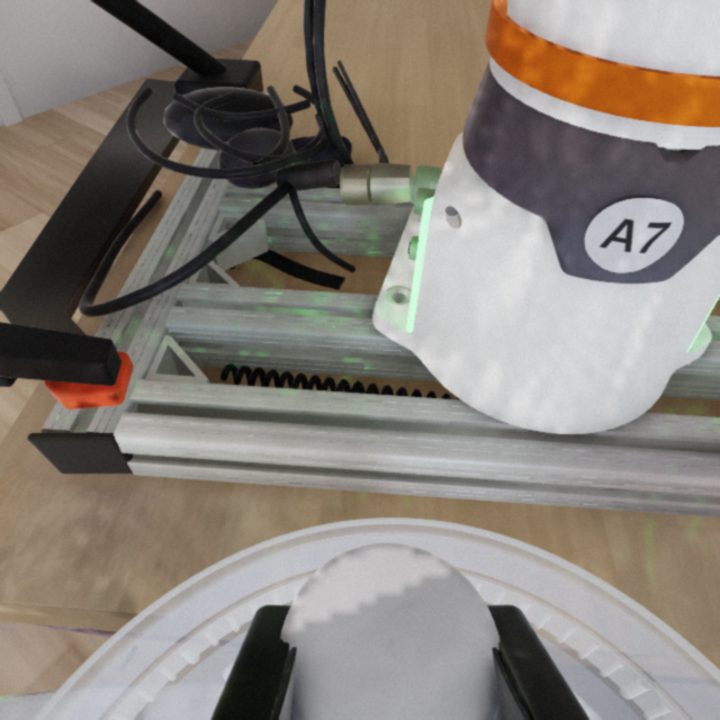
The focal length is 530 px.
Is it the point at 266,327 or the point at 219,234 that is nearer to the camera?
the point at 266,327

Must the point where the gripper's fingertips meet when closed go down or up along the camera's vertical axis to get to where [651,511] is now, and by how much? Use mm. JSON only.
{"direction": "down", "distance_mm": 30}

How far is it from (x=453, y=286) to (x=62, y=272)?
299 millimetres

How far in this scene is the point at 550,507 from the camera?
0.892 feet

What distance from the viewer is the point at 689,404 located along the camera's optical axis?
1.049 ft

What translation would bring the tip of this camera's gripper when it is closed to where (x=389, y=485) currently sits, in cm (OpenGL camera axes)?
(1.1, -1.7, -18.7)

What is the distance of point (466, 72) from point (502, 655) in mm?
749

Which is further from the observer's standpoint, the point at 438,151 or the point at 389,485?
the point at 438,151

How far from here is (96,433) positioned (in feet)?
0.824

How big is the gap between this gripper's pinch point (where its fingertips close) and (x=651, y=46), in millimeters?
168

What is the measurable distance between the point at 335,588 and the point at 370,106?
62.2 centimetres

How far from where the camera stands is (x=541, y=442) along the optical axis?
0.830ft

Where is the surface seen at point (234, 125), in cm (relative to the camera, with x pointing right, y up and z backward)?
(-9.0, 16.9, -37.9)

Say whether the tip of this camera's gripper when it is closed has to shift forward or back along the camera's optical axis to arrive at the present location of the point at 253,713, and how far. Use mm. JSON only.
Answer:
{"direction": "back", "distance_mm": 26}

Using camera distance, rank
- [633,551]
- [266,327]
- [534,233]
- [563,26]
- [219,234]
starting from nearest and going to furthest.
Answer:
[563,26] < [534,233] < [633,551] < [266,327] < [219,234]

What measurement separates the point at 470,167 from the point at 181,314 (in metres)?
0.182

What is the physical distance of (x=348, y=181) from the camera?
1.000ft

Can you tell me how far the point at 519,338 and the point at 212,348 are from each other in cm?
18.8

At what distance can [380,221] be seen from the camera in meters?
0.385

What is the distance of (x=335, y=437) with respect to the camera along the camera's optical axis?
0.829ft

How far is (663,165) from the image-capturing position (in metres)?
0.167

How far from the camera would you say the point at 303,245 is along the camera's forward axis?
1.330ft

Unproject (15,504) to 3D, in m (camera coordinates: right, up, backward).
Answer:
(-0.174, -0.073, -0.266)

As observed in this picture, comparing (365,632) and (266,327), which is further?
(266,327)

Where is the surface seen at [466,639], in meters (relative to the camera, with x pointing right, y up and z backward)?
(0.013, -0.035, -0.067)

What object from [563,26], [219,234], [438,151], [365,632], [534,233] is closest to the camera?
[365,632]

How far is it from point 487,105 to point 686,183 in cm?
7.5
